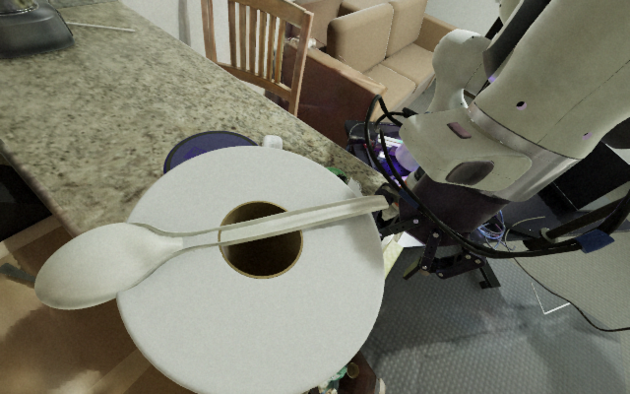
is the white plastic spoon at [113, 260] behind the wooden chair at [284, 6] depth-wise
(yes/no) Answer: no
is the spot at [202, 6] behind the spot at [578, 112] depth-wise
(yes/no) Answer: yes
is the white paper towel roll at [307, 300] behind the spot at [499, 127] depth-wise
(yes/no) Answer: no
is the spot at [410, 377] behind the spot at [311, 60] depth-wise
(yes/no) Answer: no
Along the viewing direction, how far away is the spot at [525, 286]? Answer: 62.1 in
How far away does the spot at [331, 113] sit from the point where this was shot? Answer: 61.4 in
